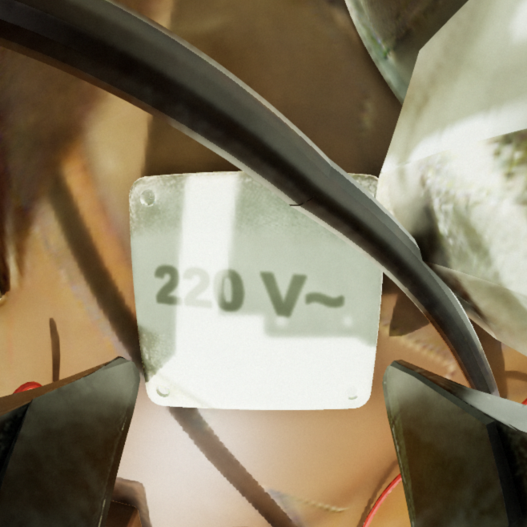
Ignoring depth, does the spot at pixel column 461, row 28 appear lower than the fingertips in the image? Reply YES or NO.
NO.

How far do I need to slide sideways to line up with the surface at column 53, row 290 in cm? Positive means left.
+8.5

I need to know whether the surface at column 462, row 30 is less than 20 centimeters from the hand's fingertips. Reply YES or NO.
YES.

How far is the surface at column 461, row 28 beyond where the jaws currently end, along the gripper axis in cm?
0.9

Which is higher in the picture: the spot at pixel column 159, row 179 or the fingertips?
The spot at pixel column 159, row 179.

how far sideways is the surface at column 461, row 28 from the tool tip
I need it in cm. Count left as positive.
-4.5

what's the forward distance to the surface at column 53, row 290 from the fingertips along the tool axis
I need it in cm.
2.7

